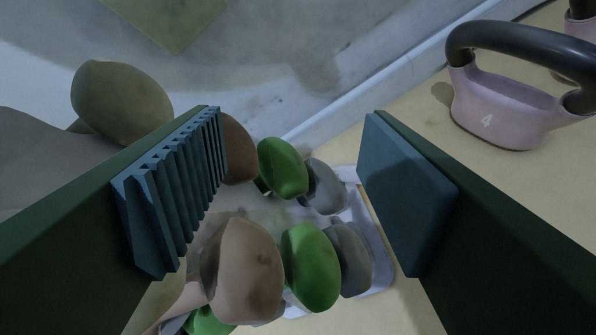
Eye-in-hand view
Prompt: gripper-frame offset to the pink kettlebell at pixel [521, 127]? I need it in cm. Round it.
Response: 28 to the right / 6 down / 19 forward

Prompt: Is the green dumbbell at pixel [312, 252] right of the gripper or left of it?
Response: right

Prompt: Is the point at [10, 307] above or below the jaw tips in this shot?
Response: below

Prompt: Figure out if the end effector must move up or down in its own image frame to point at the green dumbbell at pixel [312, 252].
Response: down

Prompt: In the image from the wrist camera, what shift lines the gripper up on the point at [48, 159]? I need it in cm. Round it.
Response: 12 to the left / 2 down

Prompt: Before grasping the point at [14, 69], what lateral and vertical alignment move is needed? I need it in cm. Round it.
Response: 28 to the left / 1 up

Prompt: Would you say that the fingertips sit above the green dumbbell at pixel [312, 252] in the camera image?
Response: yes

